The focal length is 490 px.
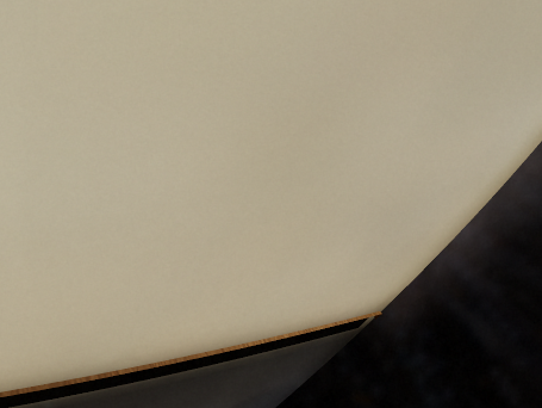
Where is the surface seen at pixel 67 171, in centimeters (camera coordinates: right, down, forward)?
(-10.1, -1.9, 23.0)

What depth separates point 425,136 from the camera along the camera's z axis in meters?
0.371

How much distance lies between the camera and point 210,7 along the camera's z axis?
0.667 feet

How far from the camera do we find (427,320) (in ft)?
2.022

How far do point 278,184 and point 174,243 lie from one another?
0.262ft

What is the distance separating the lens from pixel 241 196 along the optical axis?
318 millimetres

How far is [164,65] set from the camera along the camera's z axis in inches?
8.45

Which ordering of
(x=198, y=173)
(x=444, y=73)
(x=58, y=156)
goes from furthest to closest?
(x=444, y=73), (x=198, y=173), (x=58, y=156)

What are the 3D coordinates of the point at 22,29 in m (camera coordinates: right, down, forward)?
(-0.093, -0.071, 0.165)

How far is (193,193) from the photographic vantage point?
293 millimetres

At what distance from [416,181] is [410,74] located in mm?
138

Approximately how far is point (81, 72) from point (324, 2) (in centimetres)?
12.0

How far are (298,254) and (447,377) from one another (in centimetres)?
32.2

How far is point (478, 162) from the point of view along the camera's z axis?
17.89 inches

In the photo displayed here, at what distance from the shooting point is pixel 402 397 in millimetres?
642

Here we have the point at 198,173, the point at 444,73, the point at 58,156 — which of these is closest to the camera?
the point at 58,156

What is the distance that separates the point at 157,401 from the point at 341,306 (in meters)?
0.252

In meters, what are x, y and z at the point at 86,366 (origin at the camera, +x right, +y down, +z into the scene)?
(-0.163, 0.142, 0.393)

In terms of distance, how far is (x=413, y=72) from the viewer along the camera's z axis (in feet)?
0.998

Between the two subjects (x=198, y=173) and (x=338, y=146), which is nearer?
(x=198, y=173)

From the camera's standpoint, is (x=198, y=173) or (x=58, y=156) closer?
(x=58, y=156)
